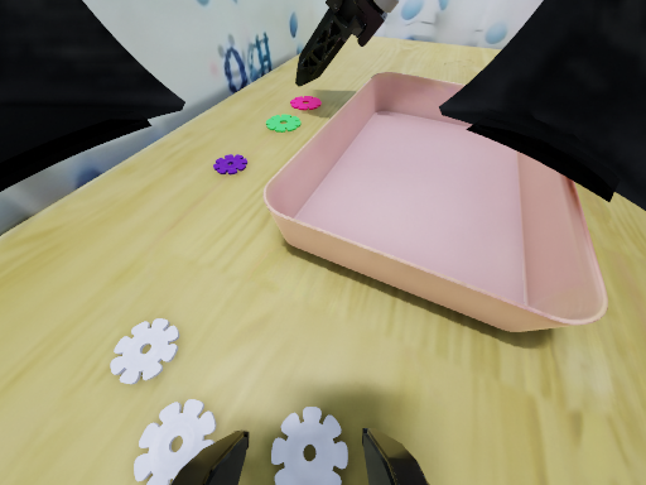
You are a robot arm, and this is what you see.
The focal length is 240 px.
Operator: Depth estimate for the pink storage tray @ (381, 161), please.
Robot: 23.4 centimeters
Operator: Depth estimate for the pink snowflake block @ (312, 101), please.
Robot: 32.1 centimeters
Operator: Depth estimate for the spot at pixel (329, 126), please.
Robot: 20.3 centimeters
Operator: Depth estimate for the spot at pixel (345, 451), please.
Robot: 10.0 centimeters
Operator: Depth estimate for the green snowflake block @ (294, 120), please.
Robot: 28.6 centimeters
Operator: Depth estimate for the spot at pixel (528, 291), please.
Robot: 14.6 centimeters
